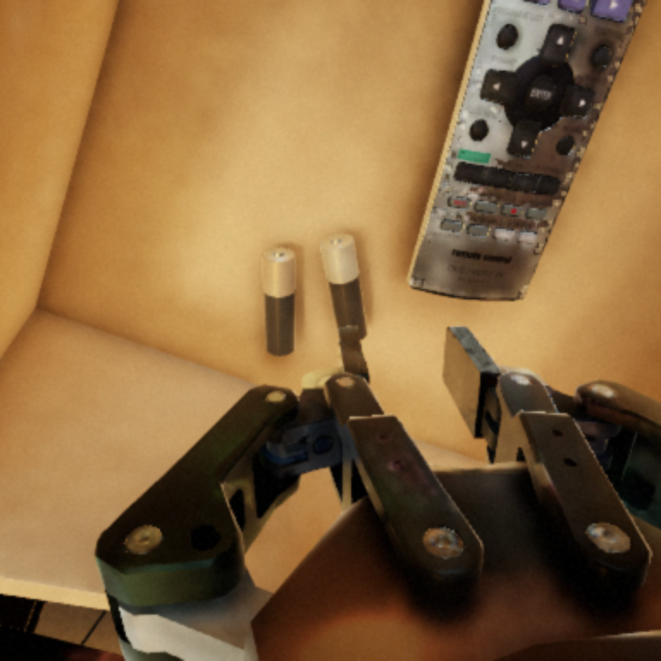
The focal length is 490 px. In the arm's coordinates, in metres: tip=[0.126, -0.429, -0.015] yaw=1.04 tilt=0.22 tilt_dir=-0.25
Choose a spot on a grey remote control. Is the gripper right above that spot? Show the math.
Grey remote control: at (556, 92)
Where the gripper would land: (371, 276)
Error right in the image ≈ 0.054 m
Error up in the image ≈ 0.077 m
Image right, in the arm's axes = (cos(yaw), sin(yaw)) = (cos(1.04), sin(1.04)) = (0.506, 0.862)
Image up, in the arm's axes = (-sin(yaw), cos(yaw)) = (-0.862, 0.506)
Move = error right · image right + error up · image up = 0.054 · (0.506, 0.862) + 0.077 · (-0.862, 0.506) = (-0.039, 0.086) m
Goal = tip + move = (0.126, -0.429) + (-0.039, 0.086) = (0.087, -0.343) m
Distance to move = √((-0.039)² + 0.086²) = 0.094 m
Lined up (within 0.02 m)? 0.094 ≥ 0.02, so no
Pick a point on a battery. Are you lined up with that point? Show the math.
Battery: at (281, 265)
Where the gripper would land: (371, 276)
Error right in the image ≈ -0.040 m
Error up in the image ≈ 0.015 m
Image right, in the arm's axes = (cos(yaw), sin(yaw)) = (cos(1.04), sin(1.04)) = (0.506, 0.862)
Image up, in the arm's axes = (-sin(yaw), cos(yaw)) = (-0.862, 0.506)
Move = error right · image right + error up · image up = -0.040 · (0.506, 0.862) + 0.015 · (-0.862, 0.506) = (-0.033, -0.027) m
Goal = tip + move = (0.126, -0.429) + (-0.033, -0.027) = (0.093, -0.456) m
Distance to move = √((-0.033)² + (-0.027)²) = 0.043 m
Lined up (within 0.02 m)? 0.043 ≥ 0.02, so no
